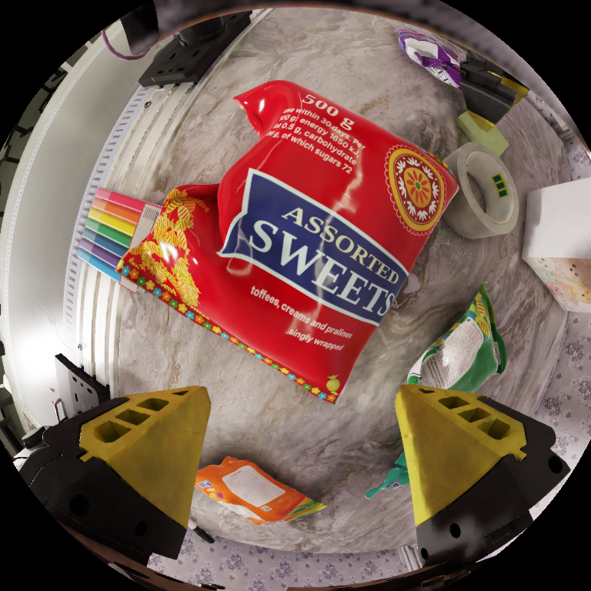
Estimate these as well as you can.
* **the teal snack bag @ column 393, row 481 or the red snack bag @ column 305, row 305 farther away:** the teal snack bag
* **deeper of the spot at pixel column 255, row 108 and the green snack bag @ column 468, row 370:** the green snack bag @ column 468, row 370
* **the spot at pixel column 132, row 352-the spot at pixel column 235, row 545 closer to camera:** the spot at pixel column 132, row 352
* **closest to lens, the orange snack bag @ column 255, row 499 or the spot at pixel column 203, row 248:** the spot at pixel column 203, row 248
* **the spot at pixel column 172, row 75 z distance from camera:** 15.2 cm
